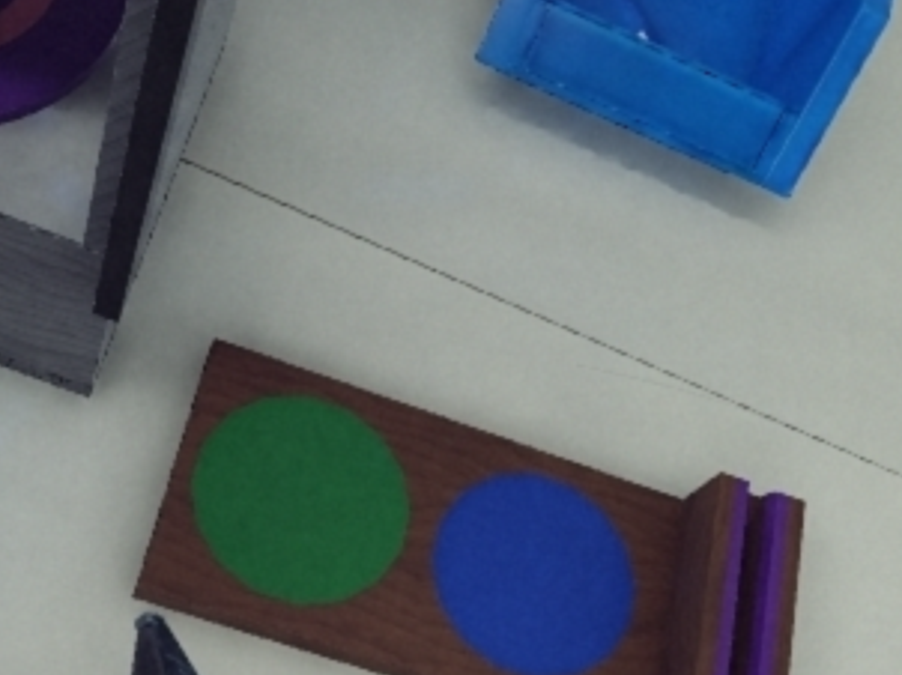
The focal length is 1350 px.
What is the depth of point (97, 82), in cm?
35.2
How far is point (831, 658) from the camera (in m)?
0.449
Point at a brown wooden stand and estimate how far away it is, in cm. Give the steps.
Position in the image: (303, 533)
Opposite edges: (176, 458), (791, 647)
Size in the image = √((791 - 176)² + (647 - 458)²) = 643 px
Actual size ≈ 19.1 cm
Depth = focal length × actual size / size in the image = 1350 × 19.1 / 643 = 40.1 cm
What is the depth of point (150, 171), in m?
0.284
